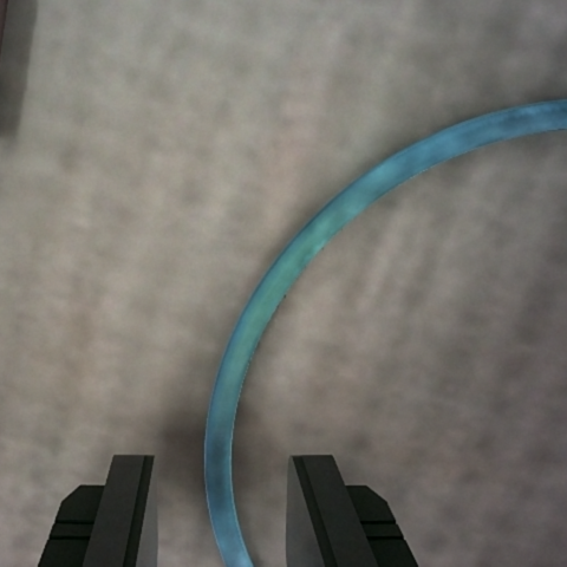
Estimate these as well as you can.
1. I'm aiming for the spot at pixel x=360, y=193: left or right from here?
right
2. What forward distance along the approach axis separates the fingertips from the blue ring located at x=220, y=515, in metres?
about 0.020 m
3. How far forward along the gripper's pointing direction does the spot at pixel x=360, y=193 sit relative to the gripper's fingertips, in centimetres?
about 1.9 cm
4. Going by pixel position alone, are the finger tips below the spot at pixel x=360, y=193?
yes
